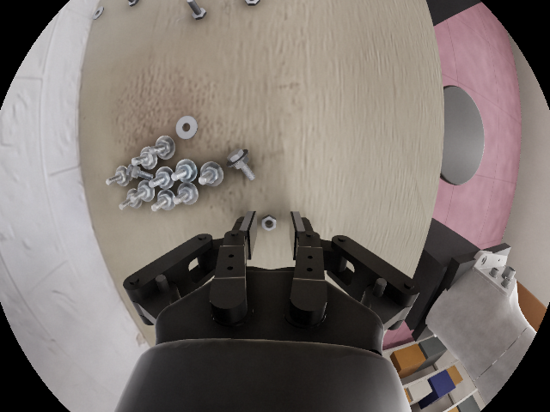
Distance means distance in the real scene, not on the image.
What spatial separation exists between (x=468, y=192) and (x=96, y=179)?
67.83 inches

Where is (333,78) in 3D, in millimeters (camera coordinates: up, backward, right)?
(103, -135, 47)

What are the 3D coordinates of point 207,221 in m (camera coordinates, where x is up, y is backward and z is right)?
(-0.014, -0.174, -0.061)

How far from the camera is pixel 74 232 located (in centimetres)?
14.7

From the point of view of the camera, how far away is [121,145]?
149 mm

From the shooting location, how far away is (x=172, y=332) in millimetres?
50

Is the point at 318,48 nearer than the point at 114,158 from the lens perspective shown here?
Yes

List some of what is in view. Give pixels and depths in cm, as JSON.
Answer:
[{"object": "loose washer", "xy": [180, 121], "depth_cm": 14.3}]

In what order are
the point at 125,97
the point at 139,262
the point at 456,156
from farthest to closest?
the point at 456,156, the point at 139,262, the point at 125,97

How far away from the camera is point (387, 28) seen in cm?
11.4

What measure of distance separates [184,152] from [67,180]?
0.522 feet

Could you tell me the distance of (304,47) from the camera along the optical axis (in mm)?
126

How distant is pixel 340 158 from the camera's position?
0.157 m

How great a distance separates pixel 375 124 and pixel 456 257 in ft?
0.749

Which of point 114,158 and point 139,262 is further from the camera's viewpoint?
point 139,262

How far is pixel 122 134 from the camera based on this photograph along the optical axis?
14.6 centimetres

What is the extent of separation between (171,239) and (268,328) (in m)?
0.161

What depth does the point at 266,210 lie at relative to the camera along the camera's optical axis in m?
0.171
